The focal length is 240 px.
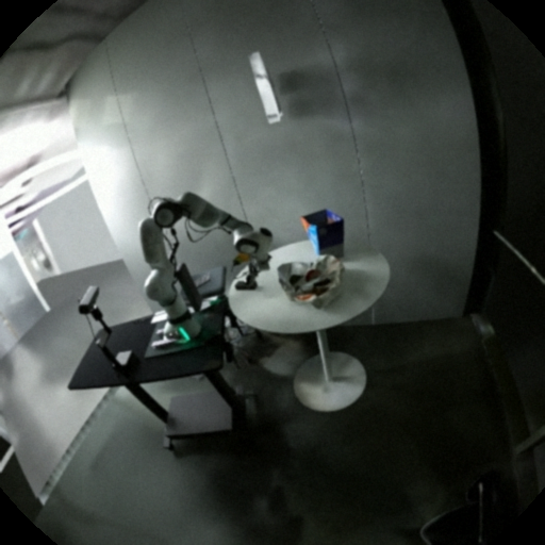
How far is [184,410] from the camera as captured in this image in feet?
5.391

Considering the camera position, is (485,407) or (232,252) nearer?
(485,407)

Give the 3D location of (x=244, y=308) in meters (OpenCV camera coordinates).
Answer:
(-0.142, 0.179, 1.185)

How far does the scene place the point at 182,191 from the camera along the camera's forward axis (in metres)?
2.010

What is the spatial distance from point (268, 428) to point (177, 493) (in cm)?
92.6

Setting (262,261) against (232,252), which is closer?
(262,261)

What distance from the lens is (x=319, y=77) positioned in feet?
4.037

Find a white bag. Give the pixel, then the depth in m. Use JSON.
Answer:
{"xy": [329, 264], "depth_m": 1.188}

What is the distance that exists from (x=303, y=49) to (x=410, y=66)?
74.3cm

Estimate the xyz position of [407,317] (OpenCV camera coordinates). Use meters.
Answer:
(1.324, 0.445, 2.066)

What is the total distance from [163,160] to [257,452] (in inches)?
101.12

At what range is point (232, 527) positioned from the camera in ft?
2.932

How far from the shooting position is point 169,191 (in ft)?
6.707

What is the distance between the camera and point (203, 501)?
107.9 centimetres

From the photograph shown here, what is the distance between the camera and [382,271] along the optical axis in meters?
1.127

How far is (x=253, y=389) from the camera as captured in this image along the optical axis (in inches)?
76.67

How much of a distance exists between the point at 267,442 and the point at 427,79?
2.837 metres

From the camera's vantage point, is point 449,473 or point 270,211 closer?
point 449,473

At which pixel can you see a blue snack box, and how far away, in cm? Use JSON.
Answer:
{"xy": [330, 235], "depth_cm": 129.1}
